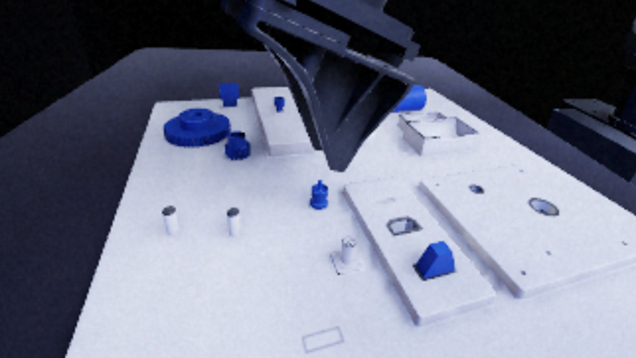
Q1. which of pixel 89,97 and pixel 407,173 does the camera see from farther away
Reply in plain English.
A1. Pixel 89,97 is deeper.

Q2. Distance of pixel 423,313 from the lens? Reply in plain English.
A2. Pixel 423,313 sits about 0.177m away.

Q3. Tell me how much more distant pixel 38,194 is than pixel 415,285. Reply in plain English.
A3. Pixel 38,194 sits 0.075m further back.

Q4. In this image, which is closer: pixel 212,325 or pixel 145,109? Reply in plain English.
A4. The closer one is pixel 212,325.

